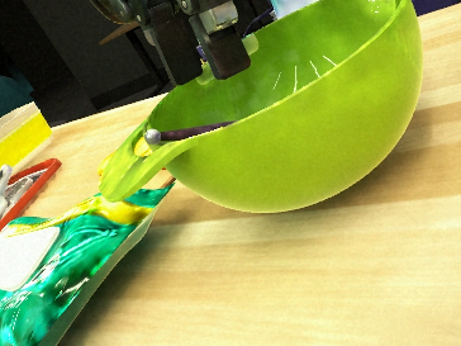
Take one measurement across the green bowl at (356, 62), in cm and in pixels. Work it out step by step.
Actual size ≈ 19.0 cm
Opposite edges: (115, 202), (422, 48)
Apparent size = √((422 - 115)² + (202 - 48)²) = 343 px
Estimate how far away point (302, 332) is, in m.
0.260
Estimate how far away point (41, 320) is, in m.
0.329
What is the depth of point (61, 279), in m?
0.350
